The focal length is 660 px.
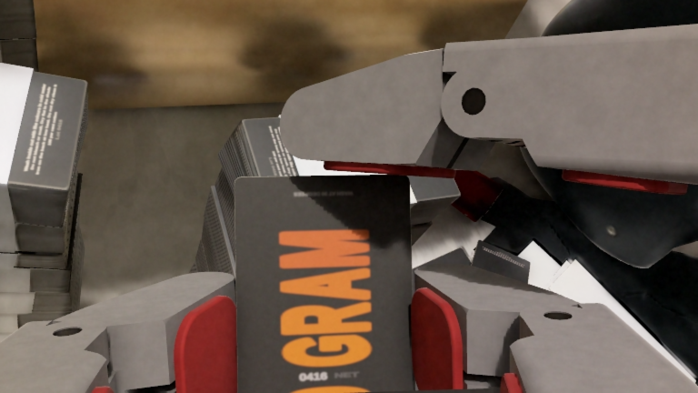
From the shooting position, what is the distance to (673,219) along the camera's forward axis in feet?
1.717

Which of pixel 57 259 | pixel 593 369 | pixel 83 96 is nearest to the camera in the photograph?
pixel 593 369

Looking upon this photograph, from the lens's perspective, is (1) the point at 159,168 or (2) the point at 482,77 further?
(1) the point at 159,168

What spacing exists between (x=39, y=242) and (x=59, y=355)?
0.153 meters

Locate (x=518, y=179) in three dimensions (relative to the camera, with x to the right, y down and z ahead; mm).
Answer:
(168, -17, 658)

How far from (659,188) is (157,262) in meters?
0.412

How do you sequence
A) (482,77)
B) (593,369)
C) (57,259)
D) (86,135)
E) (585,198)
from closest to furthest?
(593,369) → (482,77) → (57,259) → (86,135) → (585,198)

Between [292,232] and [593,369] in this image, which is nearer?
[593,369]

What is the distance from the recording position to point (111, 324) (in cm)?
15.2

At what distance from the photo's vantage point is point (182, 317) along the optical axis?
0.161 meters

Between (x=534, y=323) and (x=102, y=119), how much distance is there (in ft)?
1.514

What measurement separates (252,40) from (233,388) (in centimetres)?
37.6

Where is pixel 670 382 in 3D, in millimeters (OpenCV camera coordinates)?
(52, 30, 108)

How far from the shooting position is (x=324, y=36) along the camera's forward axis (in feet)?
1.761

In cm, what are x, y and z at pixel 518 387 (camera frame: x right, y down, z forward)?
(2.9, 3.3, 11.5)

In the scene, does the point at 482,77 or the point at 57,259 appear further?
the point at 57,259

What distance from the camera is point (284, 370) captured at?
18.5 cm

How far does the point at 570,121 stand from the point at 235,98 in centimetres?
46.6

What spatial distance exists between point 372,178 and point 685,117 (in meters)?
0.089

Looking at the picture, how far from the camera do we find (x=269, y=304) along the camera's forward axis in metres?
0.185

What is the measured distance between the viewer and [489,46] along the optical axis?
0.143m

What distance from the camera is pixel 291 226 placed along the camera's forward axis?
0.613 feet

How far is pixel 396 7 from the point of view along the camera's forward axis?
53.3cm
